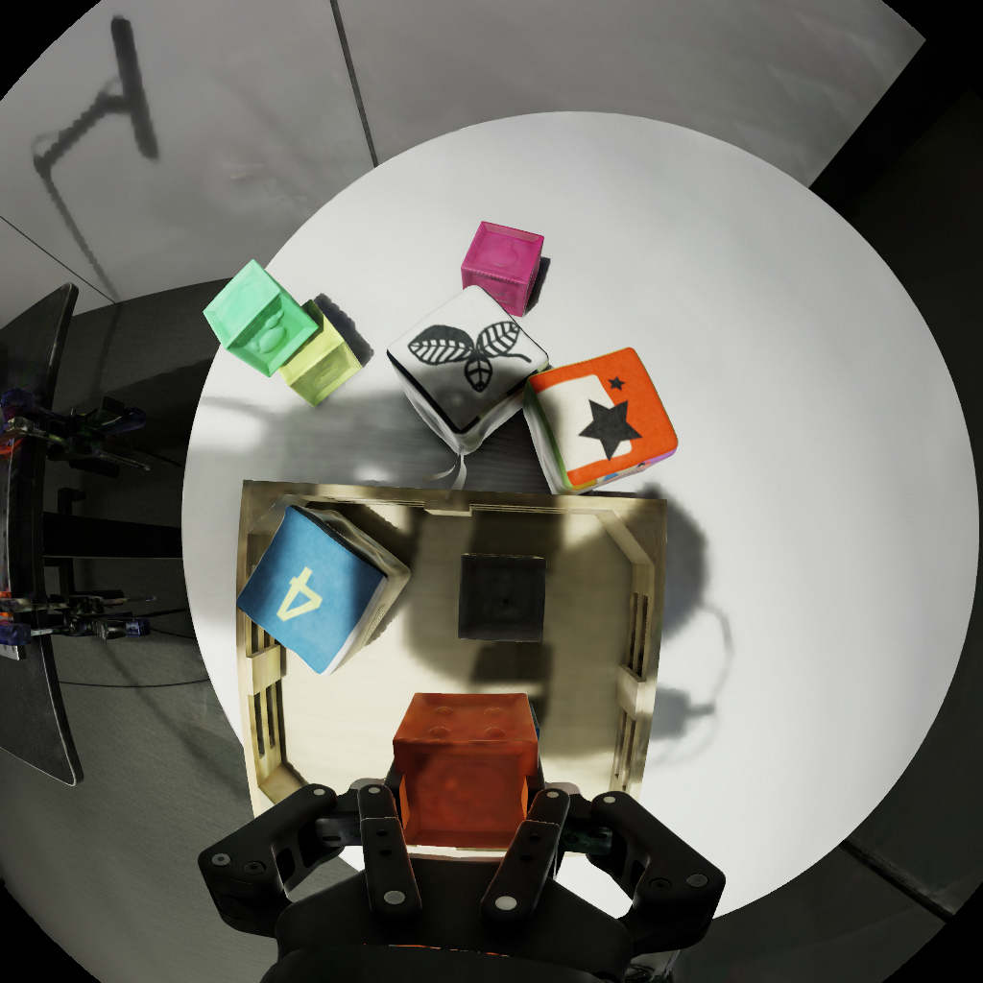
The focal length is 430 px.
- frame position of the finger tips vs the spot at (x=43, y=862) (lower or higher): Higher
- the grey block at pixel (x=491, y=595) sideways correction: Right by 1.0 centimeters
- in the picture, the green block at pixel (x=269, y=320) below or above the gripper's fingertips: Above
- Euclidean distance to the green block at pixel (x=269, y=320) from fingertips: 28.7 centimeters
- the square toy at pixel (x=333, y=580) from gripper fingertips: 13.2 centimeters
